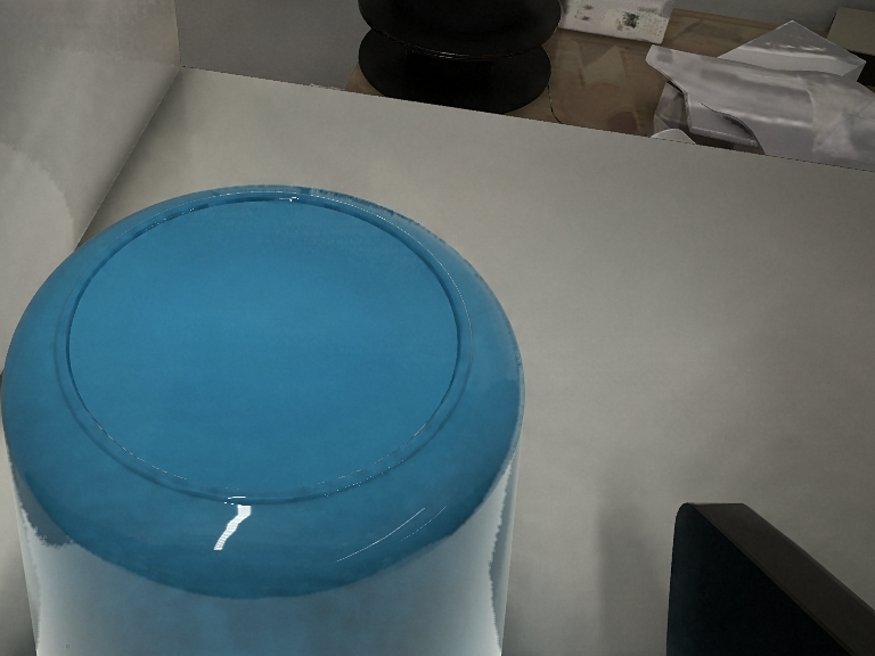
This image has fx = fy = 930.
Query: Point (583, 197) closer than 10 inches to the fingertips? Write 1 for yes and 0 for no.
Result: 1
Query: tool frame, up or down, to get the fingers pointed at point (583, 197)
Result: up
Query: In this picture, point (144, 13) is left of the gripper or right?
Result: left
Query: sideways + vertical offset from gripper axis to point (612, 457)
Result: right: 2.6 inches, then down: 0.6 inches
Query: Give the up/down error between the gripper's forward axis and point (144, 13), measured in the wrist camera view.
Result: up: 3.2 inches
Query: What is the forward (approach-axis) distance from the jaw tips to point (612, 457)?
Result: about 3.0 inches
